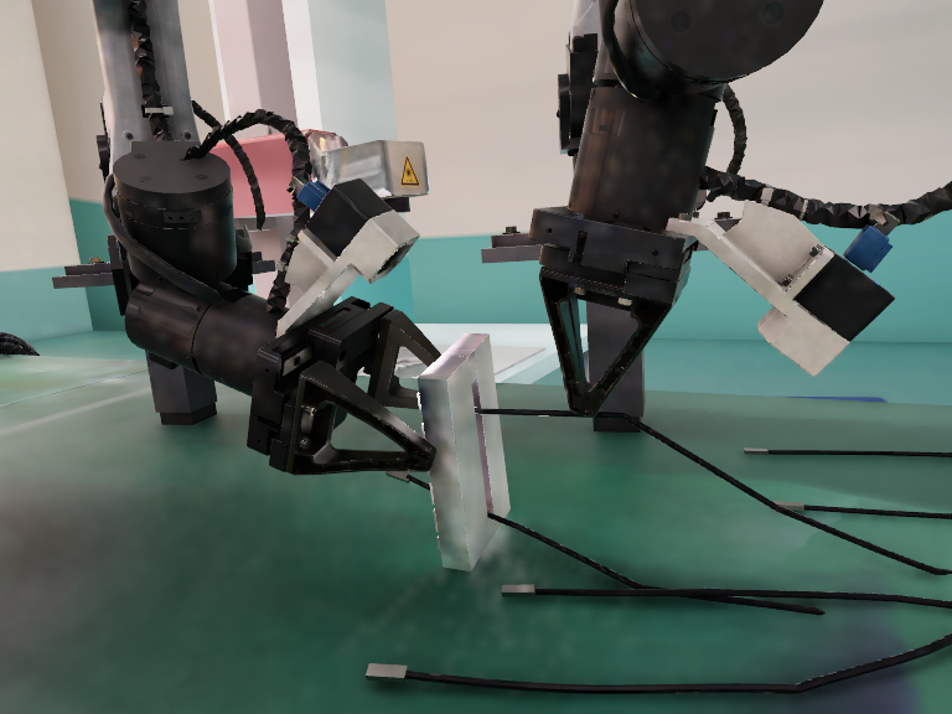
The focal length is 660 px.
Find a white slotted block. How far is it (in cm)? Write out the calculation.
Location: (469, 462)
Endpoints: (451, 346), (477, 561)
Apparent size = √((477 - 451)² + (561 - 346)²) = 217 px
Actual size ≈ 12.1 cm
Distance from the camera = focal length × actual size / apparent size = 660 × 12.1 / 217 = 36.8 cm
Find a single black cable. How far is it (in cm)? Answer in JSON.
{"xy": [528, 591], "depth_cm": 33.0}
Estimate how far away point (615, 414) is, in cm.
33.6
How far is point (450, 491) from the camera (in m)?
0.35
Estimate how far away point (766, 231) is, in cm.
28.9
